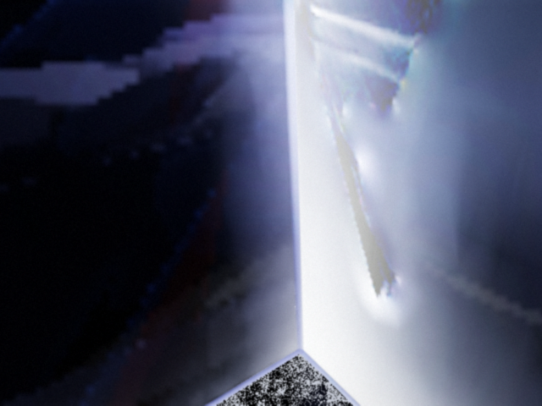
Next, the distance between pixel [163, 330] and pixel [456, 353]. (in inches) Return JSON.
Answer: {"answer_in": 8.8}
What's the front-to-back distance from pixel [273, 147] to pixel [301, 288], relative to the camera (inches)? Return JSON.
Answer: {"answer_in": 3.2}
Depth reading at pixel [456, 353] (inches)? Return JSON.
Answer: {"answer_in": 12.0}
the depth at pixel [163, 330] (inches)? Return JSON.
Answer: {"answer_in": 14.8}
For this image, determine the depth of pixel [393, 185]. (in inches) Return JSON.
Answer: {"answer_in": 11.9}
